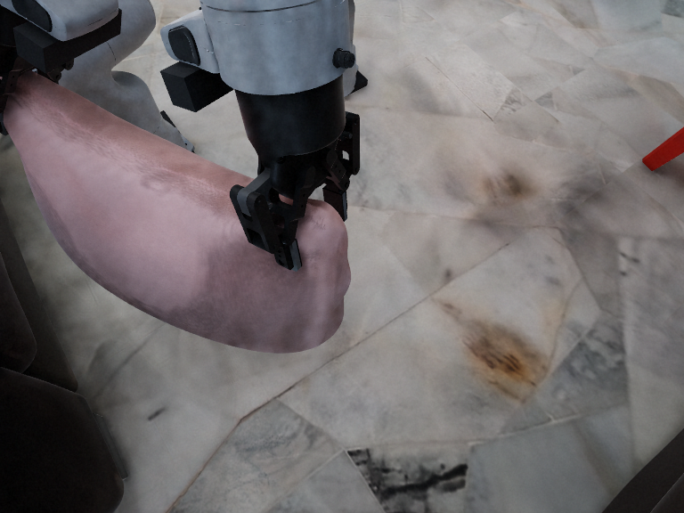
The pink pillow located at [176, 219] and the red stool located at [670, 149] sit about 114.4 cm from each other.
The distance separating the surface at [583, 36] and the surface at [625, 220] is roughly 66.2 cm.
Going straight from the surface at [285, 360] to the surface at [50, 105] covers 56.5 cm.
From the viewpoint of this photo, the surface at [285, 360] is 82.3 cm away.
From the surface at [457, 0] to the surface at [602, 52] it is 47.0 cm.
